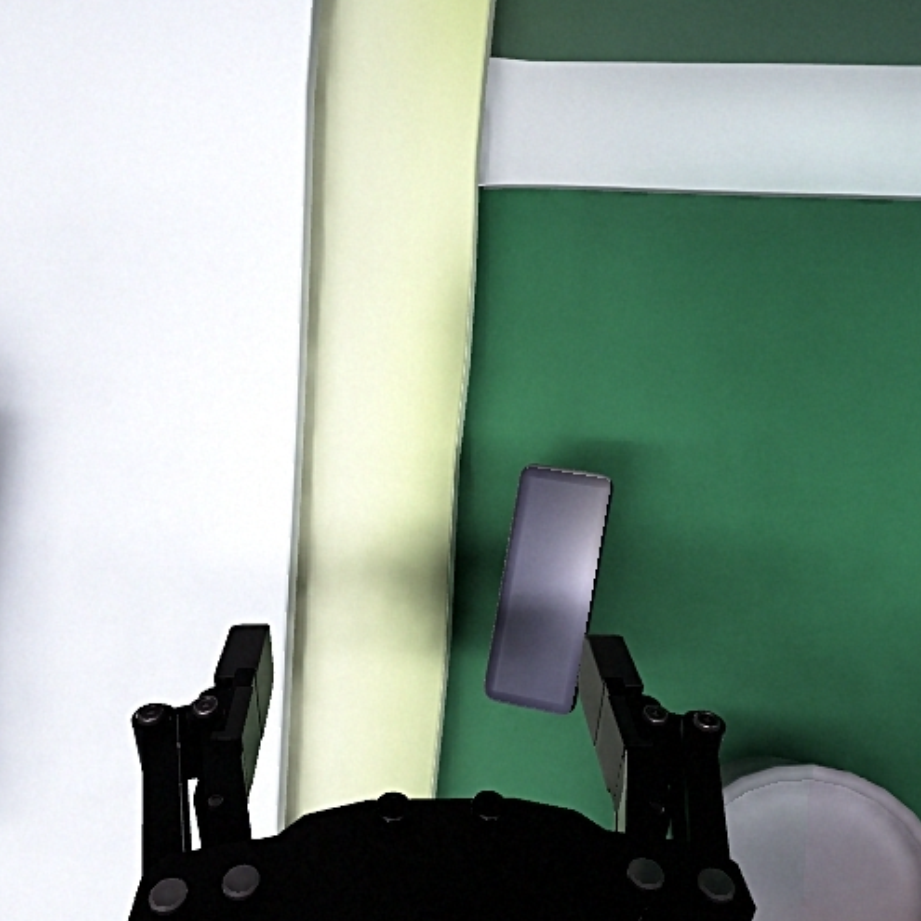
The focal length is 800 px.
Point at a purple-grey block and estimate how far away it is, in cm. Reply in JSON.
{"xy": [538, 536], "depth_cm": 24.0}
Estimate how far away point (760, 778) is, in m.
0.26
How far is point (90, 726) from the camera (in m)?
0.28
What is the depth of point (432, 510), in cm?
28.8
